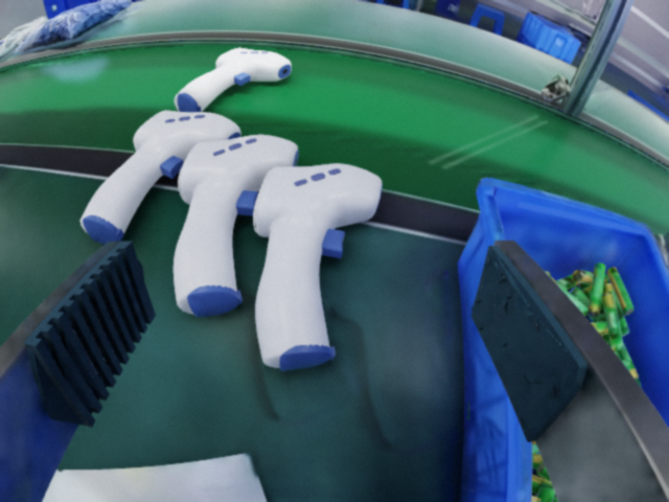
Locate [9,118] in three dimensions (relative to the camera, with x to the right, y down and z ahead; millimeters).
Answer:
(-558, -227, 353)

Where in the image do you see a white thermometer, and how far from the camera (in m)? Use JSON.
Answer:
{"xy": [114, 198], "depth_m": 0.212}

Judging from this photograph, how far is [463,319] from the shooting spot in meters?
0.21

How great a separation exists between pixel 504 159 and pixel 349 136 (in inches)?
7.36

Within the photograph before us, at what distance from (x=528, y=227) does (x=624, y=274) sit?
114mm

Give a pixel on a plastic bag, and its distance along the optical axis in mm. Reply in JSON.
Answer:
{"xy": [20, 35], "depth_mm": 517}

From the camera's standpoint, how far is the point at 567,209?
7.34 inches

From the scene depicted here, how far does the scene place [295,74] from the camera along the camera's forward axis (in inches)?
16.55

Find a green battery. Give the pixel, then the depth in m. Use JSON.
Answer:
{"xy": [614, 276], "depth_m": 0.210}

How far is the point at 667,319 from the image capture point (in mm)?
152

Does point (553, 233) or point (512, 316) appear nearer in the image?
point (512, 316)

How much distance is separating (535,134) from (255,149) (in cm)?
39.7

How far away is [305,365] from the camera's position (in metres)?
0.18

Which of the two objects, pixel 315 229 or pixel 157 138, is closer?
pixel 315 229

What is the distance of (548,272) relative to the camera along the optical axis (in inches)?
9.14

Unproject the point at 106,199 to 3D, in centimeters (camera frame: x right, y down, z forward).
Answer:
(-17.0, -3.8, 20.9)

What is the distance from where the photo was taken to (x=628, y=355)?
180 mm

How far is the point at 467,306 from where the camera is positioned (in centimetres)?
20.9

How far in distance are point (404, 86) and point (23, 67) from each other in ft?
2.94

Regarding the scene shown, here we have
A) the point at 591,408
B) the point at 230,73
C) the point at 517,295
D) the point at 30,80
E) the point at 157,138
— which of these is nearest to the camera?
the point at 591,408
